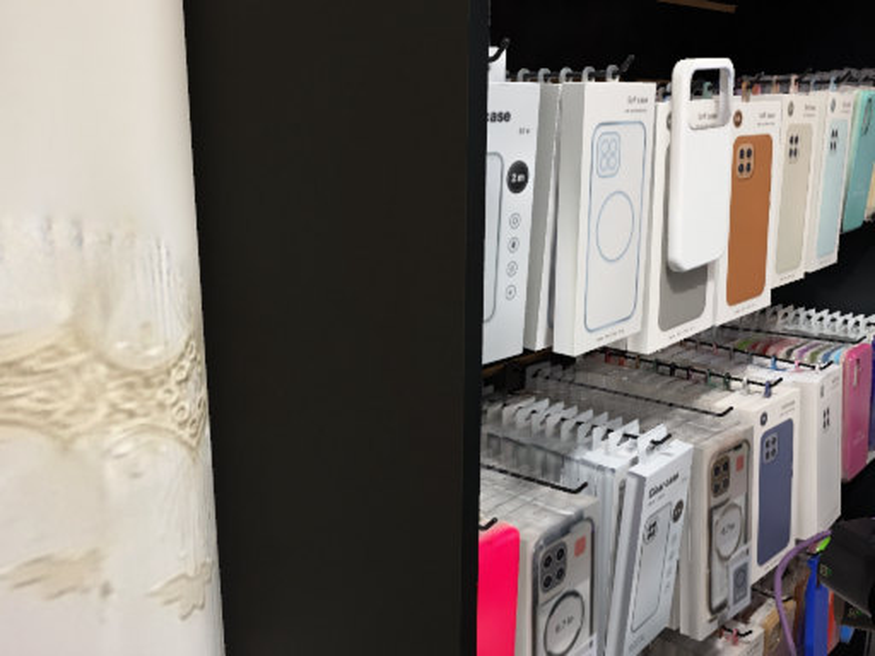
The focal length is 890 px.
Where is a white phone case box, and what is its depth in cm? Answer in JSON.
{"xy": [590, 255], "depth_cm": 57.5}
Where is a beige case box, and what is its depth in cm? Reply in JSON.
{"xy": [797, 183], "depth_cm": 83.3}
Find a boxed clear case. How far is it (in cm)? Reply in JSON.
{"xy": [650, 515], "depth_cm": 72.0}
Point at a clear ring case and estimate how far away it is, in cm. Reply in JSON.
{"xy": [713, 576], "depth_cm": 81.1}
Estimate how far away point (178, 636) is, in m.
0.627
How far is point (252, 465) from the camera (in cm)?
62.8
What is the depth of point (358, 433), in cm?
54.7
